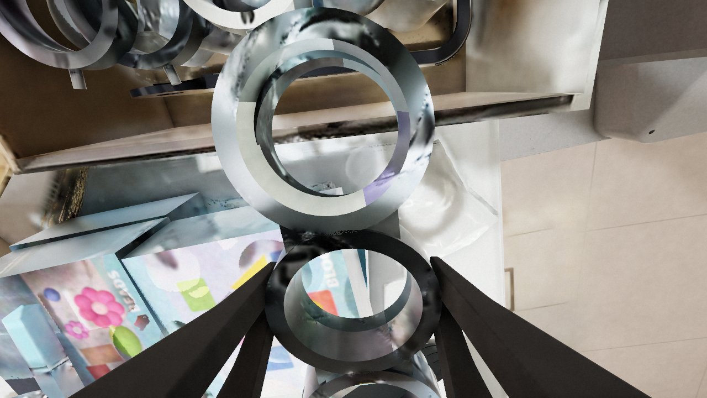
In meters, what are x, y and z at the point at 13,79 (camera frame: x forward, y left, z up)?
(0.141, 0.165, 0.058)

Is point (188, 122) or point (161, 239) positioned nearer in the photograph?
point (161, 239)

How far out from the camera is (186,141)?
0.131m

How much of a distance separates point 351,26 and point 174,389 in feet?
0.272

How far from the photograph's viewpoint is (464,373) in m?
0.089

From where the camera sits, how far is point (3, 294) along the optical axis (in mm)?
185

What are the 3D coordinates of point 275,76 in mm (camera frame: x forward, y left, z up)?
(83, 22, 35)

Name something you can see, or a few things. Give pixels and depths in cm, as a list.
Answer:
- blue toy box (155,208): 25.5 cm
- glossy rings (117,14): 12.5 cm

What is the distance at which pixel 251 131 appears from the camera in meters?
0.086

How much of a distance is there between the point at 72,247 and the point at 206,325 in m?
0.212

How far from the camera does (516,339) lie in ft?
0.199

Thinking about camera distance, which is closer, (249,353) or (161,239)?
(249,353)

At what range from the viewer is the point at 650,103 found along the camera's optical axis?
546 millimetres

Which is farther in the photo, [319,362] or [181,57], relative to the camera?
[181,57]

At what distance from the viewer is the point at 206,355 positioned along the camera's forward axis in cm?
6.2

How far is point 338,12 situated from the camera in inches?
2.68

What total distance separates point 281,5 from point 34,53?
0.372 feet

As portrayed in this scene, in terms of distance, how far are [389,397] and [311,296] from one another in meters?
0.208
